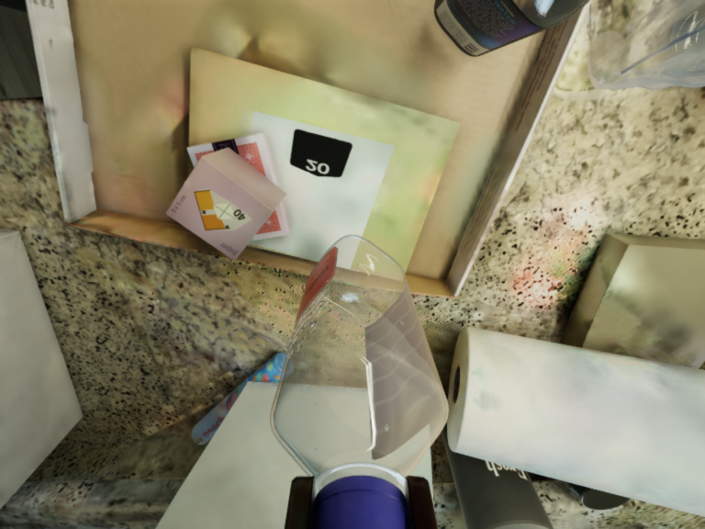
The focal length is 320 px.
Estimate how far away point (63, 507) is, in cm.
39.9
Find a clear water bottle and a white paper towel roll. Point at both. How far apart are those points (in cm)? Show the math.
Clear water bottle: at (355, 392), depth ≈ 10.7 cm
White paper towel roll: at (509, 397), depth ≈ 29.3 cm
Gap in the image plane ≈ 16.3 cm
Depth gap = 29.3 - 10.7 = 18.6 cm
Distance = √(gap in the image plane² + depth gap²) = √(16.3² + 18.6²) = 24.7 cm
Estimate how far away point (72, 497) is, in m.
0.40
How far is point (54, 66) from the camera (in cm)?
26.0
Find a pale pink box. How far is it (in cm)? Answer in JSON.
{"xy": [206, 204], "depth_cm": 23.8}
